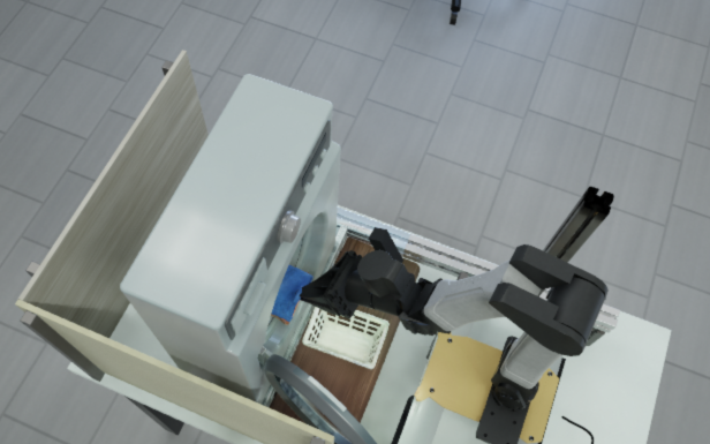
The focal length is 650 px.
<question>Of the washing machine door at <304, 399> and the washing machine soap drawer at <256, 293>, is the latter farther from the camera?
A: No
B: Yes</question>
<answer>A</answer>
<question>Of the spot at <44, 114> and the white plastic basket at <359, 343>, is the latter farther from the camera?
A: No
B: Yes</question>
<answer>A</answer>
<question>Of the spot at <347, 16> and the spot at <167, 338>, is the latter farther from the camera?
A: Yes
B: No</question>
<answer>B</answer>
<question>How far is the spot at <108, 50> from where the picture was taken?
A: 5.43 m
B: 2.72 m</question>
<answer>B</answer>
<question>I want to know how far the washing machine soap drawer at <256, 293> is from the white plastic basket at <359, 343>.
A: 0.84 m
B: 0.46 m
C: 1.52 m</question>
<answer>B</answer>
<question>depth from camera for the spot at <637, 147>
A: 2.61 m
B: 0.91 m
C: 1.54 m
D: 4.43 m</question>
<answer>A</answer>
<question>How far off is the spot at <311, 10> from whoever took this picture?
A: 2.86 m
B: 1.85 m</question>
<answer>A</answer>
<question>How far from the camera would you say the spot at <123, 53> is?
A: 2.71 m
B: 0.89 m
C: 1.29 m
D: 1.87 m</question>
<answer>A</answer>
